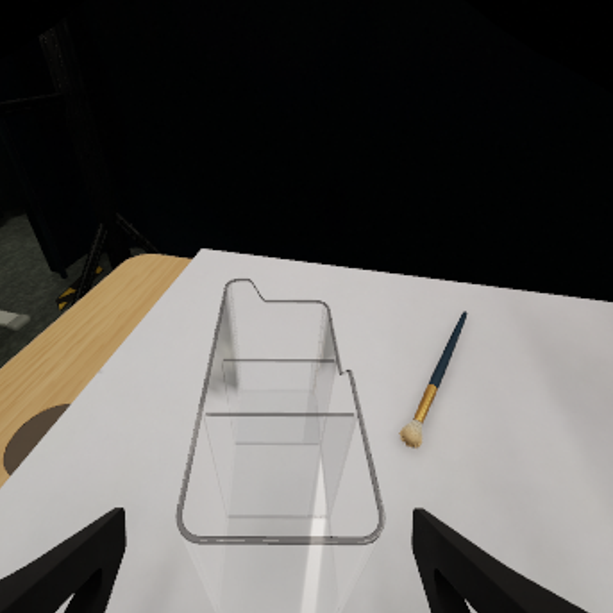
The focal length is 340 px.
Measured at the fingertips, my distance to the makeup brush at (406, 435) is 13.8 centimetres.
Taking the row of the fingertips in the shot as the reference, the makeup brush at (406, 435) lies above it.
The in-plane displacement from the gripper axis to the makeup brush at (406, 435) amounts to 8.4 centimetres right and 3.4 centimetres down.
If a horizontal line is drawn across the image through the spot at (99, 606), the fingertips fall above it.
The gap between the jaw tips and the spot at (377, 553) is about 10.5 centimetres.
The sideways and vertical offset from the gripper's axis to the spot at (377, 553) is 5.4 centimetres right and 6.9 centimetres down.
